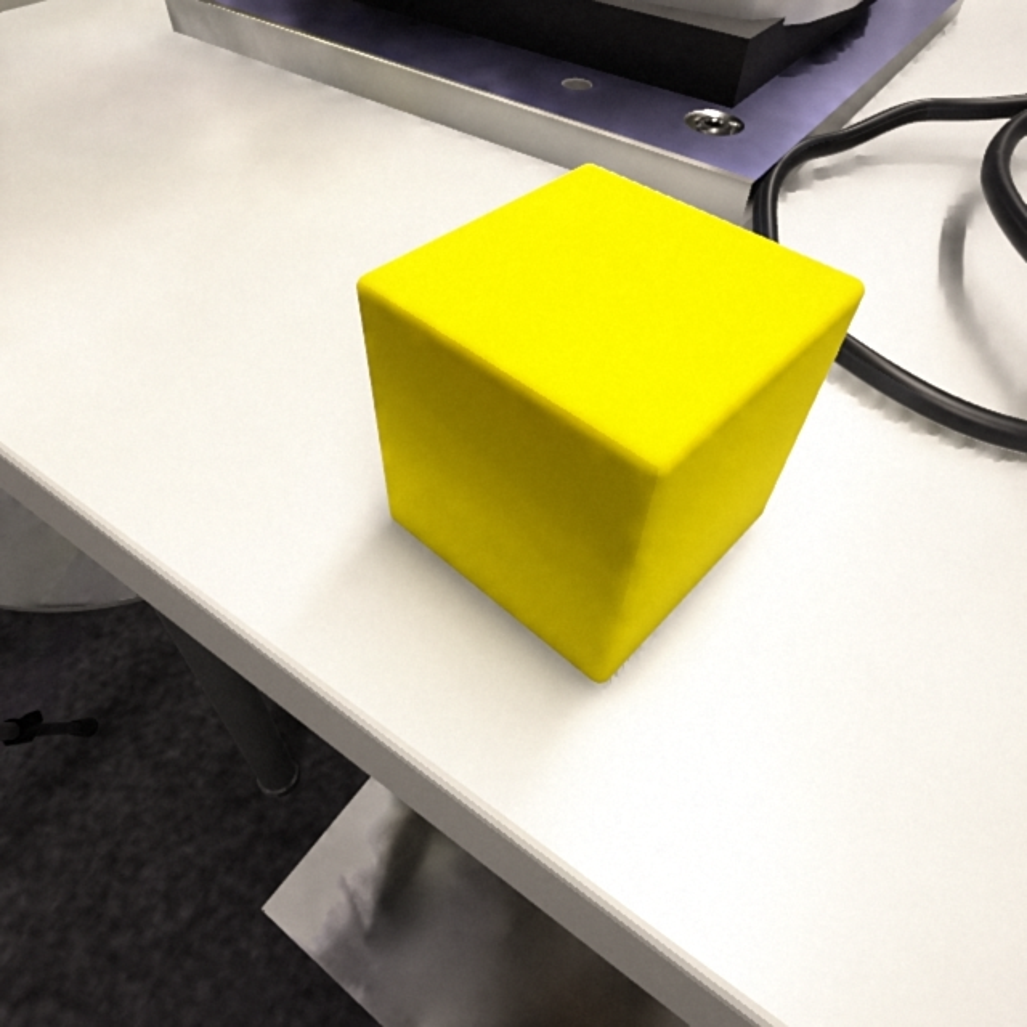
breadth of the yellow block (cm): 6.9
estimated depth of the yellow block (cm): 8.0
